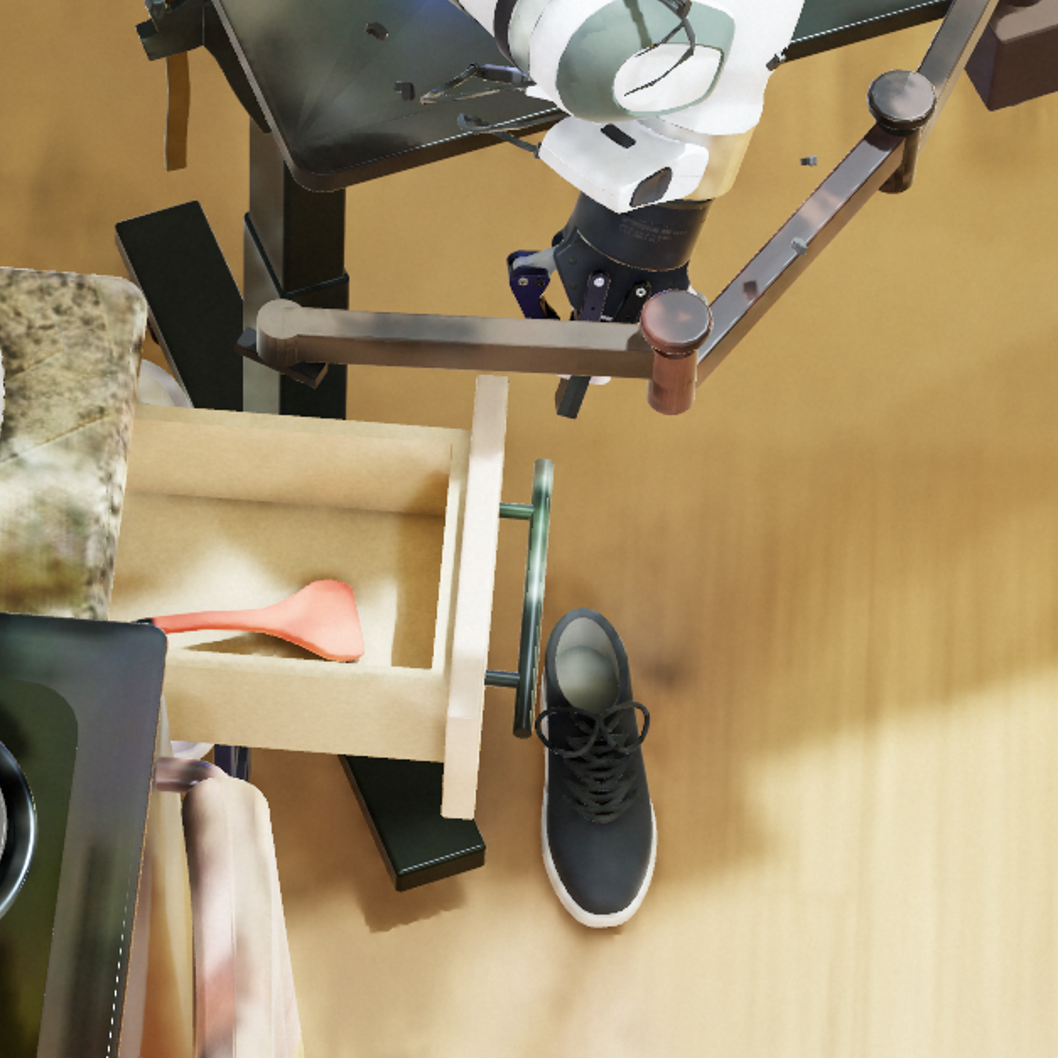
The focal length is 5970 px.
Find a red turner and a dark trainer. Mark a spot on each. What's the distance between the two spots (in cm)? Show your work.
Red turner: pixel (326, 621), depth ≈ 352.5 cm
Dark trainer: pixel (611, 876), depth ≈ 425.2 cm
Gap in the image plane ≈ 28.2 cm
Depth gap = 425.2 − 352.5 = 72.7 cm
Straight-line distance = √(gap in the image plane² + depth gap²) = √(28.2² + 72.7²) = 78.0 cm
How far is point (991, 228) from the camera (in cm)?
465.2
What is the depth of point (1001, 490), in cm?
451.1
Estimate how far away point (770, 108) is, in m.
4.71
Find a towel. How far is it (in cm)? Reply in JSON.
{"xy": [230, 809], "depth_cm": 330.3}
